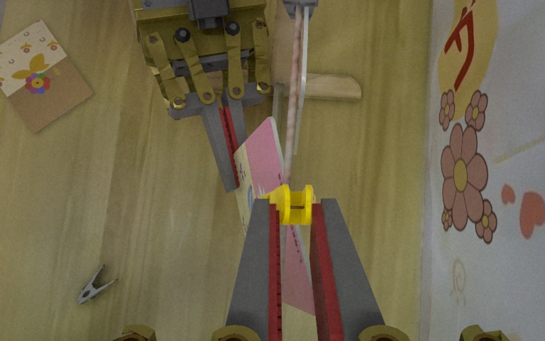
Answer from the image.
<question>Order the grey clip near column 90, row 284 and the surface at column 350, row 332 by distance to the camera: which is closest?</question>
<answer>The surface at column 350, row 332</answer>
<question>Order the surface at column 355, row 294 and the surface at column 64, row 153 by distance to the camera: which is closest?</question>
<answer>The surface at column 355, row 294</answer>
<question>Using depth, how far is the surface at column 174, row 91 from the grey clip near column 90, row 284? No need to be exact. Spell it out.</question>
<answer>Forty centimetres</answer>
<question>What depth would a depth sensor at the camera report for the surface at column 174, row 91? No need to be exact. Spell it out.</question>
<answer>Thirty-three centimetres</answer>
<question>Depth of the surface at column 155, row 67 from the viewer? No need to be exact. Spell it out.</question>
<answer>Thirty-six centimetres</answer>
<question>How far from the camera would you say the surface at column 338, row 104 is? No need to be exact. Spell it out.</question>
<answer>Sixty-nine centimetres</answer>
<question>Distance, the surface at column 338, row 104 to the surface at column 350, row 332? No need to be exact. Spell it out.</question>
<answer>Sixty centimetres</answer>
<question>Judging from the image, how far is the surface at column 64, row 153 from the surface at column 405, row 81? No need to be exact. Spell it out.</question>
<answer>Forty-seven centimetres</answer>
